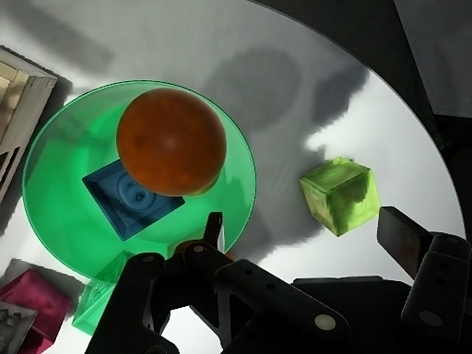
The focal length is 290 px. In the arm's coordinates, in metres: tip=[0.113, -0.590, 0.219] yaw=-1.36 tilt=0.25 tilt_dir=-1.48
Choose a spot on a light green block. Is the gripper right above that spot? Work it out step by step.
Light green block: pixel (345, 202)
Spot straight below the gripper: (238, 160)
Gap right in the image ≈ 0.094 m
Gap up in the image ≈ -0.040 m
Image right, in the arm's axes = (cos(yaw), sin(yaw)) = (cos(-1.36), sin(-1.36)) = (0.209, -0.978)
Image up, in the arm's axes = (-sin(yaw), cos(yaw)) = (0.978, 0.209)
Move = gap right · image right + gap up · image up = 0.094 · (0.209, -0.978) + (-0.040) · (0.978, 0.209) = (-0.019, -0.100) m
New position = tip + move = (0.113, -0.590) + (-0.019, -0.100) = (0.094, -0.690) m
Length of the move = √((-0.019)² + (-0.100)²) = 0.102 m
Lined up (within 0.02 m)? 0.102 ≥ 0.02, so no
